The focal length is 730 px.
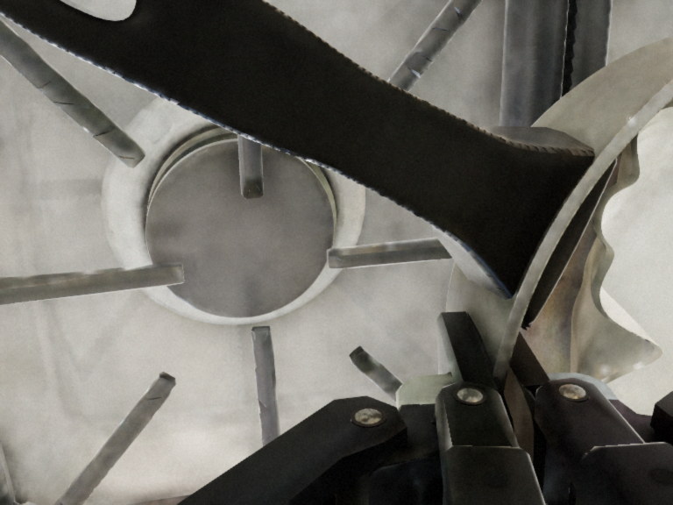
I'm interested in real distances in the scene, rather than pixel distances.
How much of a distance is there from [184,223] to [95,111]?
0.184 feet

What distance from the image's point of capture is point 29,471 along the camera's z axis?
0.294m

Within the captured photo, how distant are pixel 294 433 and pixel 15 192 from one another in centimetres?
19.6

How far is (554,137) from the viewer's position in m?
0.149

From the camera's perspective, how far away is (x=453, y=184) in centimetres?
13.3

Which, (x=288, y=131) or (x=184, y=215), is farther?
(x=184, y=215)

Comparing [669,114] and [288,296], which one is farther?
[288,296]

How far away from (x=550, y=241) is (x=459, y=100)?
0.174 metres

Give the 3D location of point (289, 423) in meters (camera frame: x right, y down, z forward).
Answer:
(-0.021, 0.076, 0.326)

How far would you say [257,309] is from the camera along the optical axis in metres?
0.273

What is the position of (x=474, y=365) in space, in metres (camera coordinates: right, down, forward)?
(0.027, 0.022, 0.142)

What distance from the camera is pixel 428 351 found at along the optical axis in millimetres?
335

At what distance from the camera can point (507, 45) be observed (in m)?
0.259

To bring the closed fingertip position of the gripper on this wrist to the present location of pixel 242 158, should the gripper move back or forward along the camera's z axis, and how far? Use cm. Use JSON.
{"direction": "forward", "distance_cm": 5.4}

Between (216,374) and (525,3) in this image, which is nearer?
(525,3)

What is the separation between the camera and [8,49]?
19.9 cm

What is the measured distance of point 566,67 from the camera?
259 millimetres

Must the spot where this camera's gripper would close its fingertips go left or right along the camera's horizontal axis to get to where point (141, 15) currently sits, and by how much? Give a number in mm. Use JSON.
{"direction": "left", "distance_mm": 61}

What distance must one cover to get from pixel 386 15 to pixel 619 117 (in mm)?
156

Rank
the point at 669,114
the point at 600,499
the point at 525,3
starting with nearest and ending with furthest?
the point at 600,499
the point at 669,114
the point at 525,3

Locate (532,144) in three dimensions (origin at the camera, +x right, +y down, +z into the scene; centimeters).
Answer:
(3.6, -2.0, 13.6)

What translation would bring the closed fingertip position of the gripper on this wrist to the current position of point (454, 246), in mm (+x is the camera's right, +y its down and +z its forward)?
(-8, -25, -19)

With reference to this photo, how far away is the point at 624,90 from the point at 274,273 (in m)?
0.153

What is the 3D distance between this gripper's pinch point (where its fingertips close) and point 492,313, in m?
0.025

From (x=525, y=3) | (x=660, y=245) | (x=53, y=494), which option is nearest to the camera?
(x=660, y=245)

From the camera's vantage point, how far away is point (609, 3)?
9.84 inches

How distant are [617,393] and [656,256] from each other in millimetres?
42
